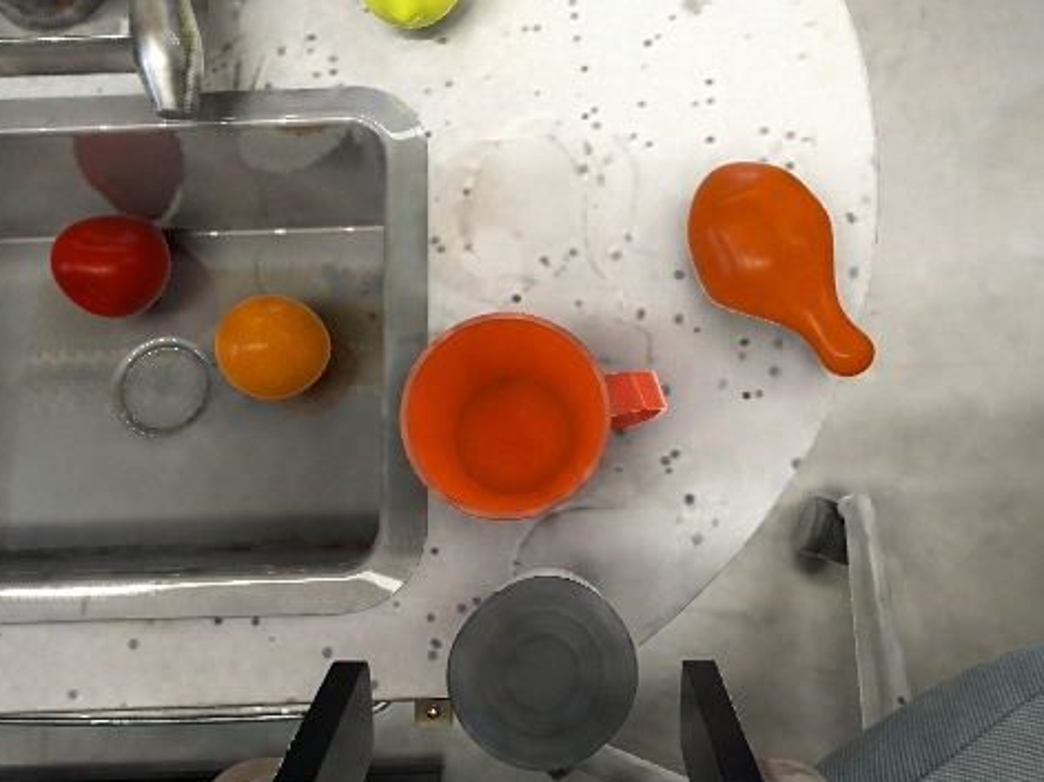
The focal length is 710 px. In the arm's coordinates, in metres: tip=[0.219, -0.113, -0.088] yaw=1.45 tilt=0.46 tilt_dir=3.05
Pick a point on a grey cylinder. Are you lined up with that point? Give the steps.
Grey cylinder: at (517, 661)
Going straight down, the gripper lands at: (528, 666)
Gap right in the image ≈ -0.002 m
Gap up in the image ≈ 0.001 m
Image right, in the arm's axes = (cos(yaw), sin(yaw)) = (cos(1.45), sin(1.45)) = (0.121, 0.993)
Image up, in the arm's axes = (-sin(yaw), cos(yaw)) = (-0.993, 0.121)
Move = gap right × image right + gap up × image up = -0.002 × (0.121, 0.993) + 0.001 × (-0.993, 0.121) = (-0.001, -0.002) m
Goal = tip + move = (0.219, -0.113) + (-0.001, -0.002) = (0.218, -0.115) m
Length of the move = √((-0.001)² + (-0.002)²) = 0.002 m
Lined up (within 0.02 m)? 0.002 < 0.02, so yes
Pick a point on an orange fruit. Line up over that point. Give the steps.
Orange fruit: at (295, 342)
Going straight down, the gripper lands at: (528, 666)
Gap right in the image ≈ -0.095 m
Gap up in the image ≈ 0.104 m
Image right, in the arm's axes = (cos(yaw), sin(yaw)) = (cos(1.45), sin(1.45)) = (0.121, 0.993)
Image up, in the arm's axes = (-sin(yaw), cos(yaw)) = (-0.993, 0.121)
Move = gap right × image right + gap up × image up = -0.095 × (0.121, 0.993) + 0.104 × (-0.993, 0.121) = (-0.115, -0.082) m
Goal = tip + move = (0.219, -0.113) + (-0.115, -0.082) = (0.104, -0.195) m
Length of the move = √((-0.115)² + (-0.082)²) = 0.141 m
Already lined up (within 0.02 m)? 0.141 ≥ 0.02, so no
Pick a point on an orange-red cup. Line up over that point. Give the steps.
Orange-red cup: at (515, 399)
Going straight down, the gripper lands at: (528, 666)
Gap right in the image ≈ -0.008 m
Gap up in the image ≈ 0.075 m
Image right, in the arm's axes = (cos(yaw), sin(yaw)) = (cos(1.45), sin(1.45)) = (0.121, 0.993)
Image up, in the arm's axes = (-sin(yaw), cos(yaw)) = (-0.993, 0.121)
Move = gap right × image right + gap up × image up = -0.008 × (0.121, 0.993) + 0.075 × (-0.993, 0.121) = (-0.075, 0.001) m
Goal = tip + move = (0.219, -0.113) + (-0.075, 0.001) = (0.144, -0.112) m
Length of the move = √((-0.075)² + 0.001²) = 0.075 m
Already lined up (within 0.02 m)? 0.075 ≥ 0.02, so no
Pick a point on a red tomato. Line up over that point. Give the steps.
Red tomato: at (96, 262)
Going straight down, the gripper lands at: (528, 666)
Gap right in the image ≈ -0.175 m
Gap up in the image ≈ 0.135 m
Image right, in the arm's axes = (cos(yaw), sin(yaw)) = (cos(1.45), sin(1.45)) = (0.121, 0.993)
Image up, in the arm's axes = (-sin(yaw), cos(yaw)) = (-0.993, 0.121)
Move = gap right × image right + gap up × image up = -0.175 × (0.121, 0.993) + 0.135 × (-0.993, 0.121) = (-0.155, -0.157) m
Goal = tip + move = (0.219, -0.113) + (-0.155, -0.157) = (0.064, -0.270) m
Length of the move = √((-0.155)² + (-0.157)²) = 0.221 m
Already lined up (within 0.02 m)? 0.221 ≥ 0.02, so no
